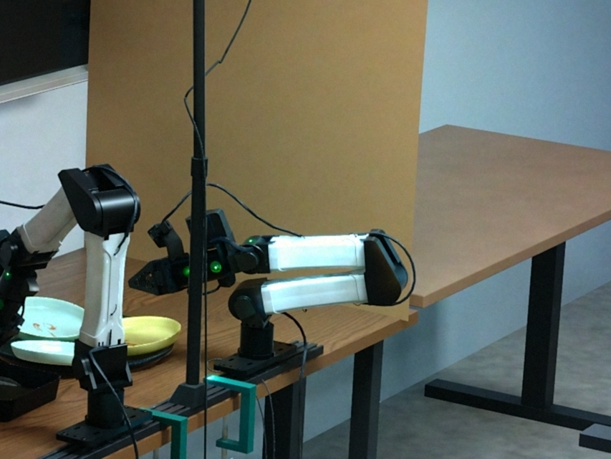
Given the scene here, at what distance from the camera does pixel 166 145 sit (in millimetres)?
5470

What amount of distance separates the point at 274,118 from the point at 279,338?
1.653 feet

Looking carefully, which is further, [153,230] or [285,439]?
[285,439]

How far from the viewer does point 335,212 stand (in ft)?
17.29

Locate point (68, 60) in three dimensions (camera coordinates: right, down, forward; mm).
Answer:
(-507, -361, 5541)

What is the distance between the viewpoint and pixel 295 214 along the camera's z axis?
5.33 meters

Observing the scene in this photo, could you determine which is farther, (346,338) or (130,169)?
(130,169)

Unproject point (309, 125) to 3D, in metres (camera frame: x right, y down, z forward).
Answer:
(0.009, -0.212, 5.264)

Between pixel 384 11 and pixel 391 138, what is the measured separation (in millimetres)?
254

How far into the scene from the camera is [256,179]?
536.1cm

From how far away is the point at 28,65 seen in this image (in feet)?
17.76

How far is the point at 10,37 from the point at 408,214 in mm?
908

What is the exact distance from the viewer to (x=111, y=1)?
17.984 feet

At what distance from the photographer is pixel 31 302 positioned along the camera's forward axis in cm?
506.5

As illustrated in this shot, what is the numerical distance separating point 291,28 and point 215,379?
886 mm

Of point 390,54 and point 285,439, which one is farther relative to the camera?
point 285,439

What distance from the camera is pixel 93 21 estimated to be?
217.15 inches
